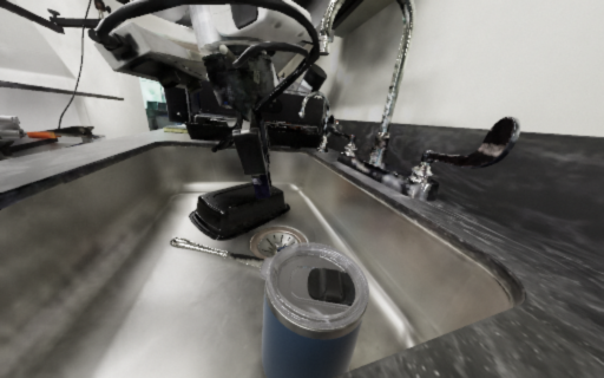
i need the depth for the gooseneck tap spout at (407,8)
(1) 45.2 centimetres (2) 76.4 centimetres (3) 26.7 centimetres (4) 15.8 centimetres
(3) 26.7 centimetres
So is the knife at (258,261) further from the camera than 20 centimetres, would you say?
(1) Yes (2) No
(1) Yes
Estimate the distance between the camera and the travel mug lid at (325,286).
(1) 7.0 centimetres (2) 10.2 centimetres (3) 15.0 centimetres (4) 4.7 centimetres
(3) 15.0 centimetres
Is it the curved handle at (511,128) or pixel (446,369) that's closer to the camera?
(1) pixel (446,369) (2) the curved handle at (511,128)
(1) pixel (446,369)
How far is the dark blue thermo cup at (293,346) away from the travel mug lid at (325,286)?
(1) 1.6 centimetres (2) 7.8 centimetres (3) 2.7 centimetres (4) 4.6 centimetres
(4) 4.6 centimetres
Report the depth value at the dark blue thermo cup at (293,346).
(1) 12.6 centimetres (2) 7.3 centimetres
(1) 12.6 centimetres
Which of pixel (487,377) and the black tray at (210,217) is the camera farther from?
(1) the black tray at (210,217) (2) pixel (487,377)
(1) the black tray at (210,217)
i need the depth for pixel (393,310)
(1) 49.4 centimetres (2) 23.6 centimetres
(2) 23.6 centimetres
